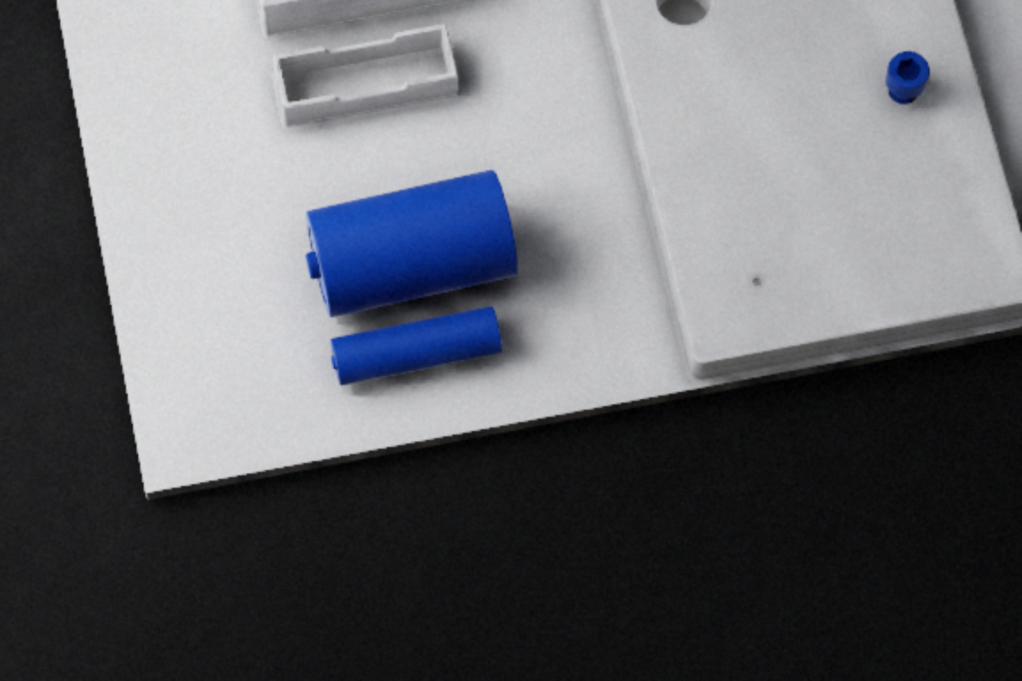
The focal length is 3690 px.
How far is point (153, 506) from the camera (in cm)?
110.0
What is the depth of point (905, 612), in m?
1.079
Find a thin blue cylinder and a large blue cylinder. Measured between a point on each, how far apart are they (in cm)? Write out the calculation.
Thin blue cylinder: at (435, 348), depth ≈ 109.6 cm
Large blue cylinder: at (361, 245), depth ≈ 108.8 cm
Offset in the image plane ≈ 3.8 cm
Depth offset = 109.6 − 108.8 = 0.8 cm
Total distance = √(offset in the image plane² + depth offset²) = √(3.8² + 0.8²) = 3.9 cm
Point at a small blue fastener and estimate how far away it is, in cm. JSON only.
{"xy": [900, 68], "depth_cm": 111.5}
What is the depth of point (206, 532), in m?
1.096
